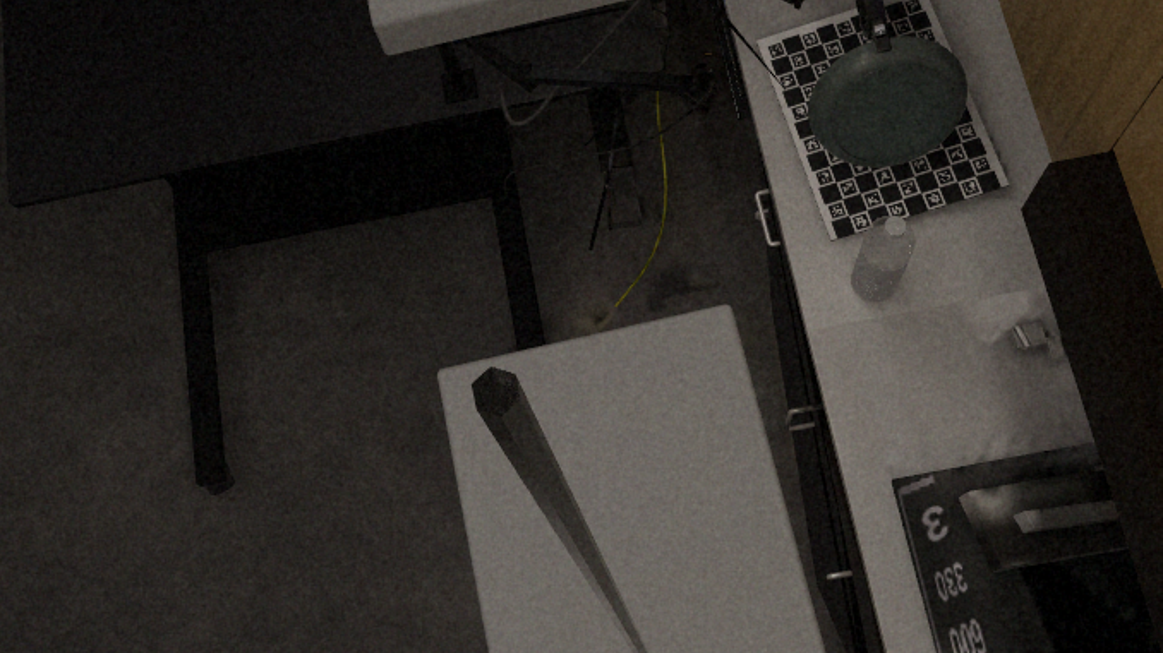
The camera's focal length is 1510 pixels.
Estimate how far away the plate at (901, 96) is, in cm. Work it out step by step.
True span ≈ 24.5 cm
Edge pixels: (816, 137), (961, 65)
Span in pixels = √((961 - 816)² + (137 - 65)²) = 162 px
Depth = focal length × true span / span in pixels = 1510 × 24.5 / 162 = 228.4 cm
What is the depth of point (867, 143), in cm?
235.9
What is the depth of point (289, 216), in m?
3.38
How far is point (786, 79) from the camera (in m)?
2.54
